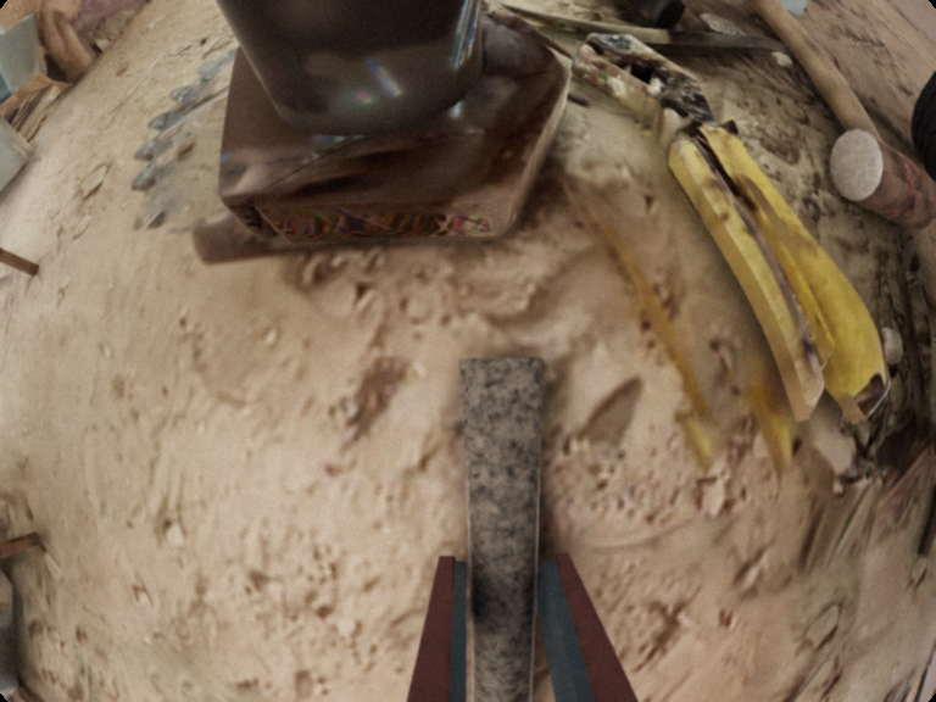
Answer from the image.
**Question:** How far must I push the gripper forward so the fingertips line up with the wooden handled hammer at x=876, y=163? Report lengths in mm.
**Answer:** 49 millimetres.

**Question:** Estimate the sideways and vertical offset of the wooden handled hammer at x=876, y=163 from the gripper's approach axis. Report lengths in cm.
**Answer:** Right: 20.9 centimetres and up: 15.9 centimetres.

